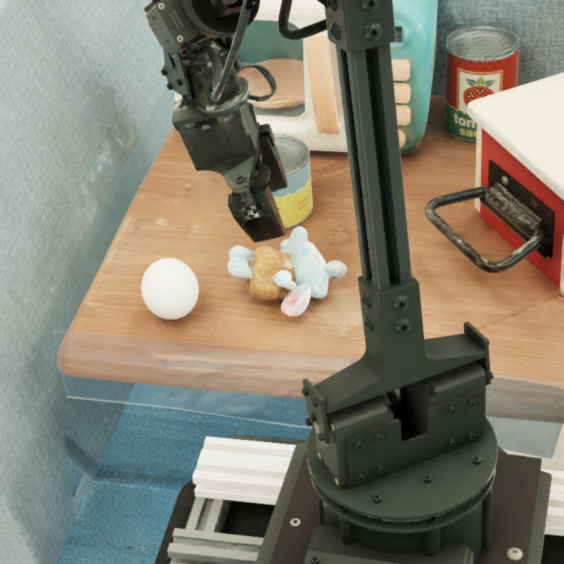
The depth of the white egg near column 168, row 293 is 98.9 cm.
The white egg near column 168, row 293 and point column 502, row 348 are 24.4 cm apart.
Point column 472, row 200 appears at a camera distance of 111.3 cm.
Point column 530, row 259 is at a depth of 104.0 cm.
